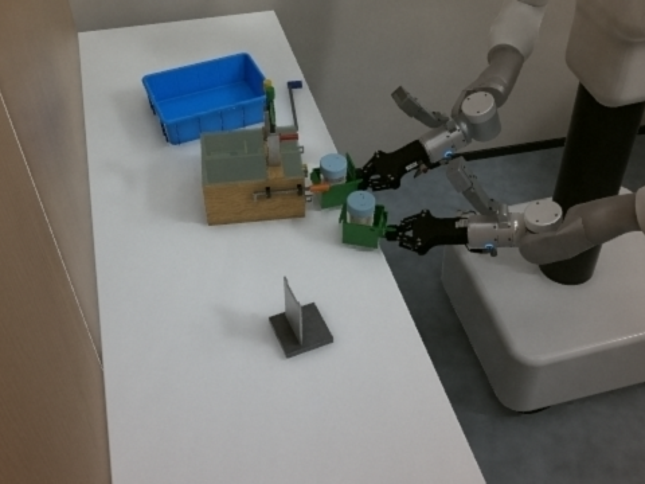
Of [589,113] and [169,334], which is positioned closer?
[169,334]

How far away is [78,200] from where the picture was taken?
49.62 inches

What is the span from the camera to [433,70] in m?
2.159

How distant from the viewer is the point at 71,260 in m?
1.065

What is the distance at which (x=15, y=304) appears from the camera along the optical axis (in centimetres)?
68.3

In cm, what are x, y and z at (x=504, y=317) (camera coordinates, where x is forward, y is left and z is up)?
(167.7, -40.8, -17.0)

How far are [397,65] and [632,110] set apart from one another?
0.855 meters

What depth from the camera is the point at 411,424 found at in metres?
1.093

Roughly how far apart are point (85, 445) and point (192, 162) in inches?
28.53

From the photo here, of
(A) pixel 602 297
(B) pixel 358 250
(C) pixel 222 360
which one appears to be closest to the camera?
(C) pixel 222 360

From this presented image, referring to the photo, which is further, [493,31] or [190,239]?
[493,31]

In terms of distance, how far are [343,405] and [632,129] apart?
30.94 inches

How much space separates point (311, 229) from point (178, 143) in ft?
1.198

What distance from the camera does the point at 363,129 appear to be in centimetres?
225.7

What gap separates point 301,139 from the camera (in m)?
1.548

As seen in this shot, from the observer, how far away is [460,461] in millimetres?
1052

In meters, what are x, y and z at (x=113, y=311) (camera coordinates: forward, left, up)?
(1.236, 0.344, -0.114)

